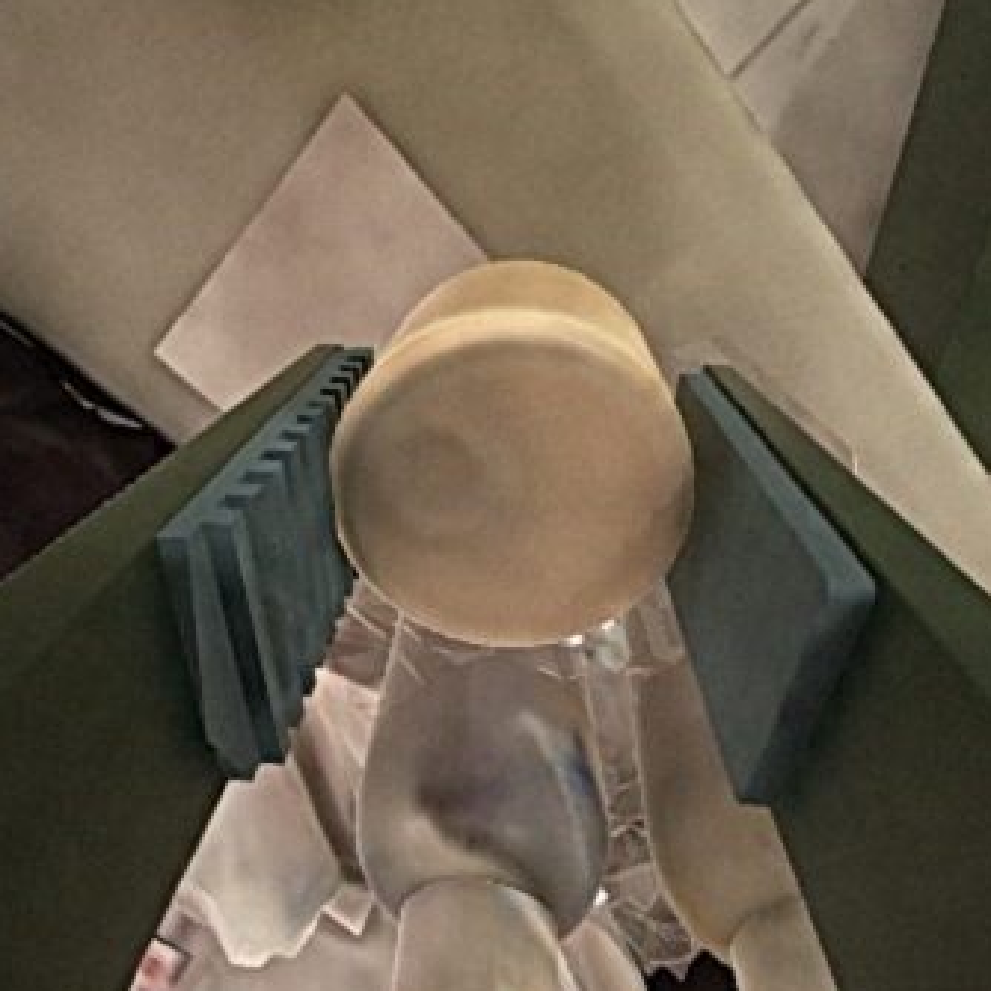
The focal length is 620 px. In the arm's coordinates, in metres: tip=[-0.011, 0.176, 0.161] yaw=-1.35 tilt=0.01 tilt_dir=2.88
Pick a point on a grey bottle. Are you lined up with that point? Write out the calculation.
Grey bottle: pixel (479, 725)
Where the gripper would land: (523, 309)
Error right in the picture ≈ -0.004 m
Error up in the picture ≈ -0.067 m
Picture right, in the arm's axes = (cos(yaw), sin(yaw)) = (cos(-1.35), sin(-1.35)) = (0.219, -0.976)
Picture up, in the arm's axes = (-sin(yaw), cos(yaw)) = (0.976, 0.219)
Move = error right × picture right + error up × picture up = -0.004 × (0.219, -0.976) + (-0.067) × (0.976, 0.219) = (-0.066, -0.011) m
Goal = tip + move = (-0.011, 0.176) + (-0.066, -0.011) = (-0.077, 0.165) m
Distance to move = √((-0.066)² + (-0.011)²) = 0.067 m
Lined up (within 0.02 m)? 0.067 ≥ 0.02, so no
